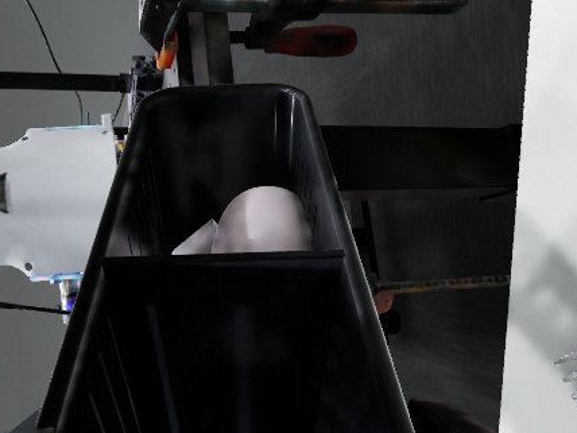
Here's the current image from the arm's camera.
The spot at (557, 234) vs the black cutlery box seen at (150, 385), which is nearer the lens? the black cutlery box seen at (150, 385)
Now determine: the spot at (566, 24) or the spot at (294, 267), which is farther from the camera? the spot at (566, 24)
is the spot at (178, 91) nearer to camera compared to the spot at (120, 414)
True or false? false
Tell me the distance from the camera to the spot at (154, 372). Give it in mm. 138mm
What depth would a depth sensor at the camera report for the spot at (322, 235)? Give it in mm. 142mm
